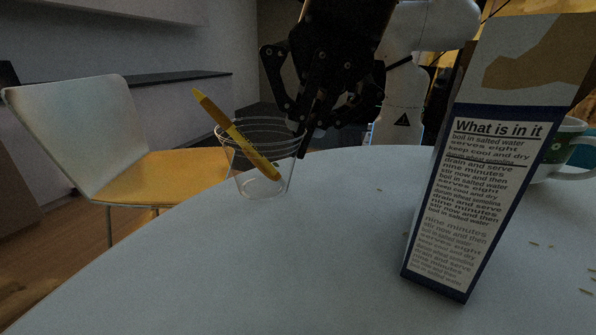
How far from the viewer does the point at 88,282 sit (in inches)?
6.14

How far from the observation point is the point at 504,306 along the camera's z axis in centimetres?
15.2

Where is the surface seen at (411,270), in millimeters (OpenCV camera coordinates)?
(80, 72, 162)

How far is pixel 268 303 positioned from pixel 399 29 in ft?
2.111

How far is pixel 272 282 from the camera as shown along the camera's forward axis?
6.35 inches

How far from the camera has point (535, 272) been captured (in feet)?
0.583

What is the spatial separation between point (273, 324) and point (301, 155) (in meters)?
0.154

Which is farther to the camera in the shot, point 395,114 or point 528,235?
point 395,114

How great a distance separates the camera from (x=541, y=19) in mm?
87

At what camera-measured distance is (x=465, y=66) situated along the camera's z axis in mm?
192

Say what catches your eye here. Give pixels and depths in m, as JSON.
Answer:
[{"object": "seat", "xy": [61, 121], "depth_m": 0.685}, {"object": "dark blue box", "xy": [541, 51], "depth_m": 0.090}, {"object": "yellow pen", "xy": [211, 110], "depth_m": 0.227}]

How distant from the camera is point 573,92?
0.094 meters

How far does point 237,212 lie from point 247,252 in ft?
0.178

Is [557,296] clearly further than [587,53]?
Yes

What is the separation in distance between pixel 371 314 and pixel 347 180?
0.563 ft

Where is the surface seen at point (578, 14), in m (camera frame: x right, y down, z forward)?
(0.100, -0.055, 0.083)

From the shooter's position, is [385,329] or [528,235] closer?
[385,329]

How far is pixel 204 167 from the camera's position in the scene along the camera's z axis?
92.8 cm
